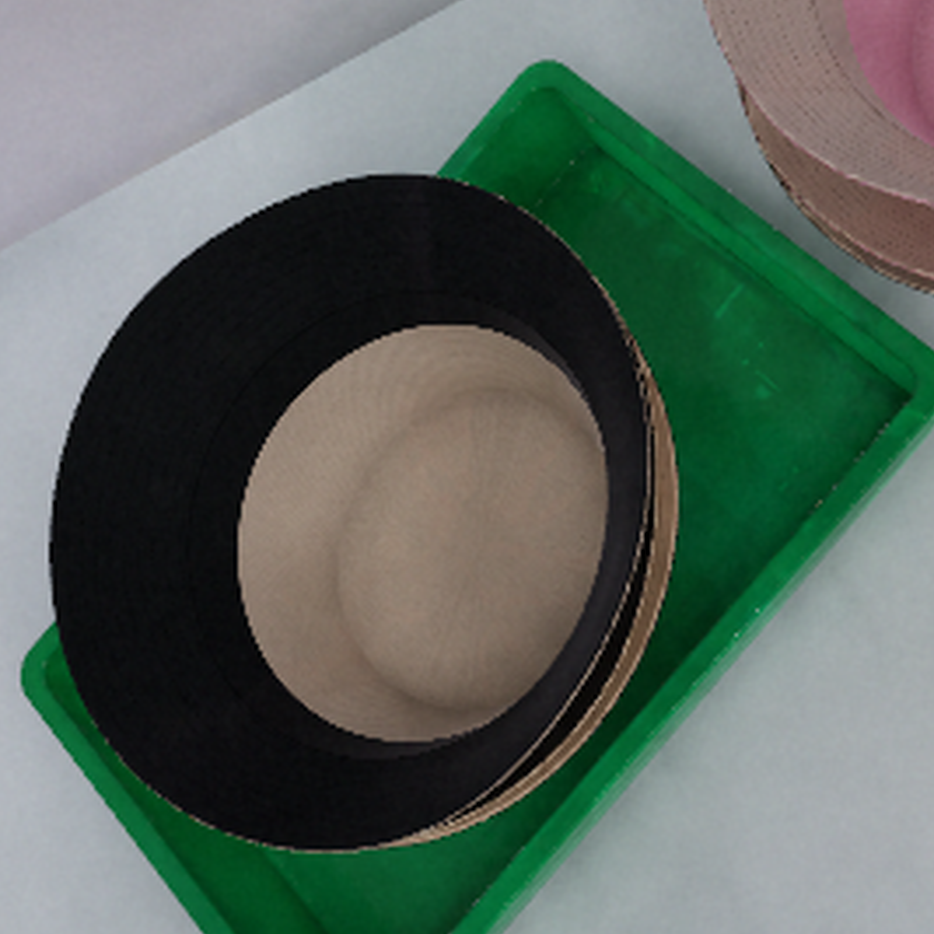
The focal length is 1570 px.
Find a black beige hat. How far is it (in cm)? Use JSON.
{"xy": [334, 543], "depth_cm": 69.4}
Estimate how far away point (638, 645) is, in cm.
55.0
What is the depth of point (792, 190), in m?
0.577
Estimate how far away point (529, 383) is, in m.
0.669
